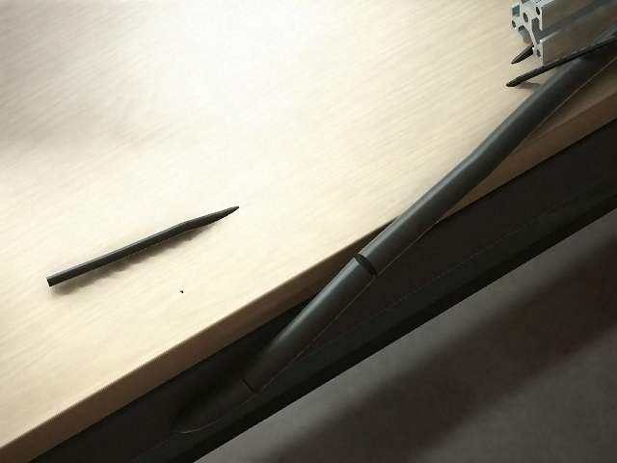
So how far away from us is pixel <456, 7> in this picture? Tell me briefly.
Relative to the camera, pixel <456, 7> sits at a depth of 35 inches.
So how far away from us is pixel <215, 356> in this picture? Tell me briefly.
Relative to the camera, pixel <215, 356> sits at a depth of 31 inches.
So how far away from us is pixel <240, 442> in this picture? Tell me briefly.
Relative to the camera, pixel <240, 442> sits at a depth of 61 inches.
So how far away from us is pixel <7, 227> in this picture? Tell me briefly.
Relative to the camera, pixel <7, 227> sits at a depth of 32 inches.
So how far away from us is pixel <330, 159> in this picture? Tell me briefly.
Relative to the camera, pixel <330, 159> sits at a depth of 32 inches.
